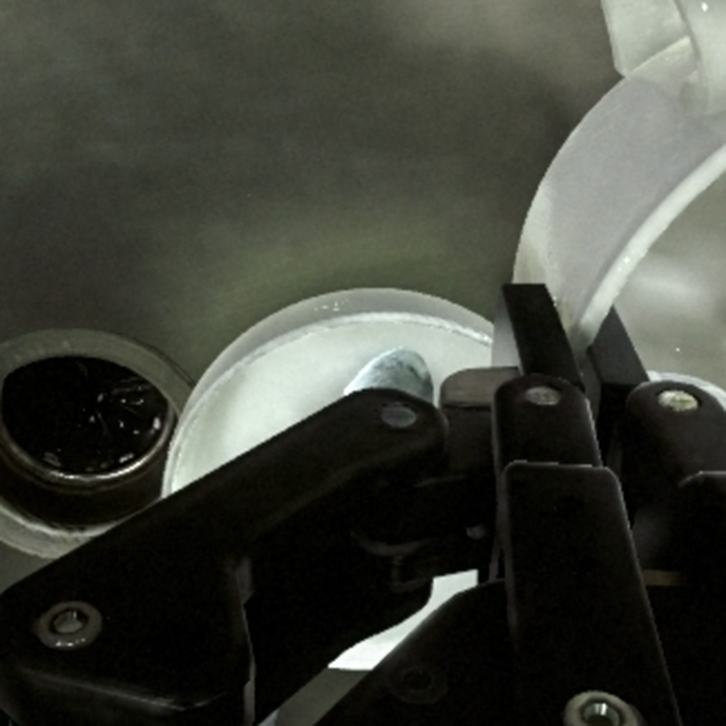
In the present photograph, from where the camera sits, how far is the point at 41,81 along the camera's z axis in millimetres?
372

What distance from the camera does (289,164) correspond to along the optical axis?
402mm

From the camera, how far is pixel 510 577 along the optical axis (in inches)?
3.56

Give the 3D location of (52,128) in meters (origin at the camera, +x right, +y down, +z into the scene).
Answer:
(-0.113, -0.085, 0.381)

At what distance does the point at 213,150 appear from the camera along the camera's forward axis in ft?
1.296

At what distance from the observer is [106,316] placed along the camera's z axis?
1.387ft

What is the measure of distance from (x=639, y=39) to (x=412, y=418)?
0.099 meters

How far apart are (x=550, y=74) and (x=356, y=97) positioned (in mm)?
75

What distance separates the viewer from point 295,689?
0.115 meters

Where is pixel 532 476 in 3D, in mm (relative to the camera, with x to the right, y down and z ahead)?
(17, 11, 102)

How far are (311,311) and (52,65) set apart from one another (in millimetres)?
126

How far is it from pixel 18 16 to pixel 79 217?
75 mm

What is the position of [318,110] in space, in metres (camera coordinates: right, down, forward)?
(-0.017, -0.095, 0.393)

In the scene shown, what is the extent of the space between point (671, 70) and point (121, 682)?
0.423 ft

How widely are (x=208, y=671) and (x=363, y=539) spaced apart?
0.046 metres

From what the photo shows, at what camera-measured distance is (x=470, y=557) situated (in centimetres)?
12.7

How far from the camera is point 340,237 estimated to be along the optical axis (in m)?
0.419

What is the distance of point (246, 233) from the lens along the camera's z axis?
0.414 meters
